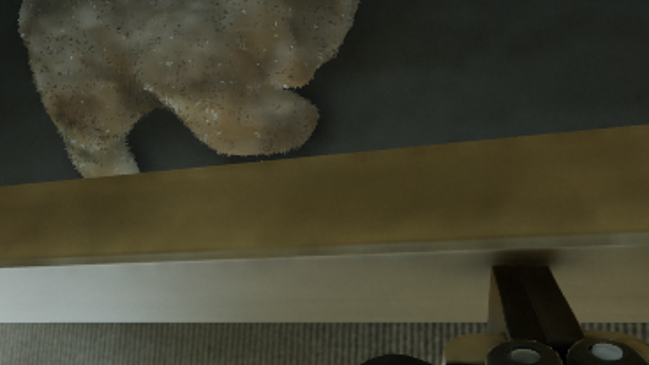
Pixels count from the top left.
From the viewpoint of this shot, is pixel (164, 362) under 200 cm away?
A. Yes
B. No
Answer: A
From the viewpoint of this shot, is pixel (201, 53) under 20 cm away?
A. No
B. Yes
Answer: A
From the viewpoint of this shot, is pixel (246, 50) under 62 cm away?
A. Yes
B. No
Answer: A
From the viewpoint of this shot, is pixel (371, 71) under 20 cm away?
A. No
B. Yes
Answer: A
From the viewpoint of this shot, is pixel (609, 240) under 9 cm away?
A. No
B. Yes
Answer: A
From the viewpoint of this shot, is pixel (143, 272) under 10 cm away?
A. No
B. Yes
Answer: A
